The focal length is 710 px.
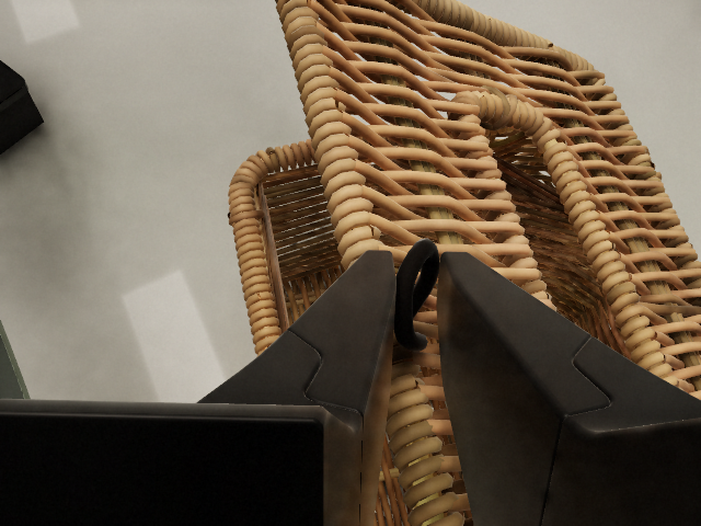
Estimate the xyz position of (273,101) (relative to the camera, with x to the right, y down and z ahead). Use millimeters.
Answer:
(-39, -81, 354)

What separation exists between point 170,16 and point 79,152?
0.096m

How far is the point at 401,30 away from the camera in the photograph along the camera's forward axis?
0.175 metres

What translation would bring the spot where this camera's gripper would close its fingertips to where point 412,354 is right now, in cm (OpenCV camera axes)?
(0.1, 1.2, 0.6)

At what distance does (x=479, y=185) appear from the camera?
159 mm

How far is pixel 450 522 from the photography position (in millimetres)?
105

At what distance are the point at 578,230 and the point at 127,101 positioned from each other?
248mm

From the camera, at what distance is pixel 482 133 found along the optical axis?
0.560 ft

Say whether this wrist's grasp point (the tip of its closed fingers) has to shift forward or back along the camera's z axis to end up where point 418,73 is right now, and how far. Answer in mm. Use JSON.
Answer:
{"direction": "forward", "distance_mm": 61}

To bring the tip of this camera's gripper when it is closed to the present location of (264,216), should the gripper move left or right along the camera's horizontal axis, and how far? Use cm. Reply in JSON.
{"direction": "left", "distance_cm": 3.7}

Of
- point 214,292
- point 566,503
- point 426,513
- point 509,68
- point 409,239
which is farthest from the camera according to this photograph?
point 214,292

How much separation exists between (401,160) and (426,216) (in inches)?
3.75

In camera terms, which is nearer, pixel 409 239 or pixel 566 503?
pixel 566 503

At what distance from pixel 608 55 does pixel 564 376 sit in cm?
35.4

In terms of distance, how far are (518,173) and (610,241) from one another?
0.065 meters

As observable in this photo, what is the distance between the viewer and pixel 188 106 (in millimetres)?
350

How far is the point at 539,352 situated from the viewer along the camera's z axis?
2.89 inches

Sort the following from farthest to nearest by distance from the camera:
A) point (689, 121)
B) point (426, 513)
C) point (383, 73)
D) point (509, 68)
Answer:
point (689, 121), point (509, 68), point (383, 73), point (426, 513)

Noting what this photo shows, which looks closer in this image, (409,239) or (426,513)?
(426,513)

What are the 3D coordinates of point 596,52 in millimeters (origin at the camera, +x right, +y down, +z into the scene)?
(132, -113, 380)

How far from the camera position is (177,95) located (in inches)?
13.90

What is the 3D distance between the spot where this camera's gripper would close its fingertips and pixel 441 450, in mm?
29

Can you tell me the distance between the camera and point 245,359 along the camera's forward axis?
0.290m

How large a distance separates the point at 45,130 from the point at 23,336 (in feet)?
0.349

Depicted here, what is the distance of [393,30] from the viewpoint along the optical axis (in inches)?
6.88

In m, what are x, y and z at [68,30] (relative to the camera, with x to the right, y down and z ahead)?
(-0.148, -0.122, 0.370)
